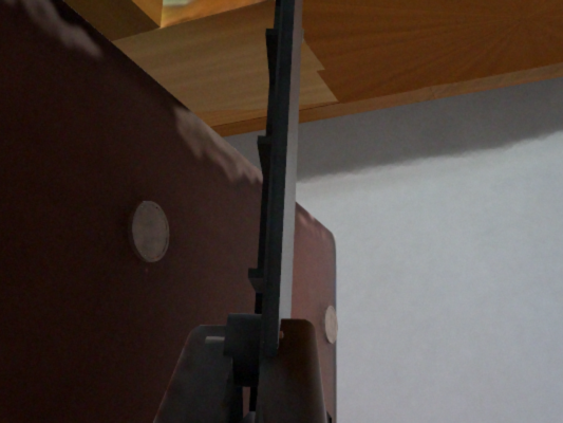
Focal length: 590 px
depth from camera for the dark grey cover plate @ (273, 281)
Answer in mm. 69
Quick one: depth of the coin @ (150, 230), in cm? 19.8
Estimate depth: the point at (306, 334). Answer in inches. 2.9
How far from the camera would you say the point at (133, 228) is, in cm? 19.0
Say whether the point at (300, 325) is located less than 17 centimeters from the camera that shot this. Yes.
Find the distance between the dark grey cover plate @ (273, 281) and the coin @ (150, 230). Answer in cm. 13.6
